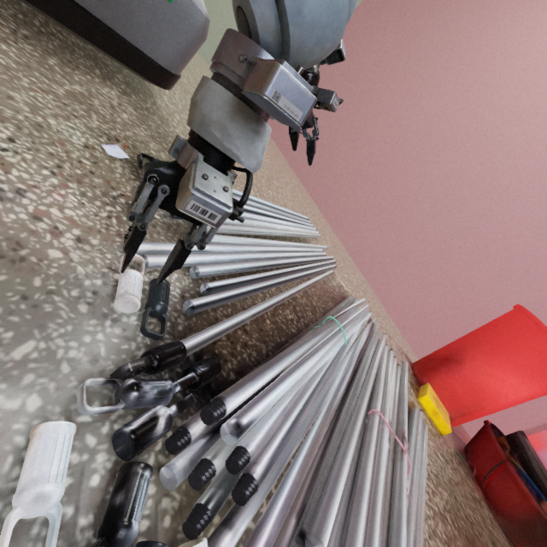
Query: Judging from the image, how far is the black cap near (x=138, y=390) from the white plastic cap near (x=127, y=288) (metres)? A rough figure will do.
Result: 0.12 m.
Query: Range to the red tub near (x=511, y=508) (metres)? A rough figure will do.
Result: 0.98 m.
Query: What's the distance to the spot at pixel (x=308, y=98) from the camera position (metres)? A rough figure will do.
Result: 0.21 m.
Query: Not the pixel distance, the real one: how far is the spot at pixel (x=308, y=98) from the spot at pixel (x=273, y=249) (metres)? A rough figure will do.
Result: 0.60 m.
